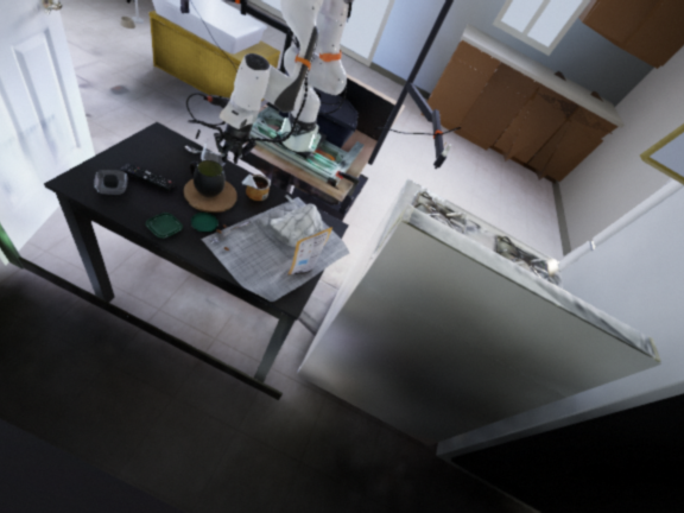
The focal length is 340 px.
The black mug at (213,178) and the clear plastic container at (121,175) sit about 12.2 in from each other.
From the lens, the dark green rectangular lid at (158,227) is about 43.5 in away.
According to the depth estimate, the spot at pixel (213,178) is 45.9 in from the camera.
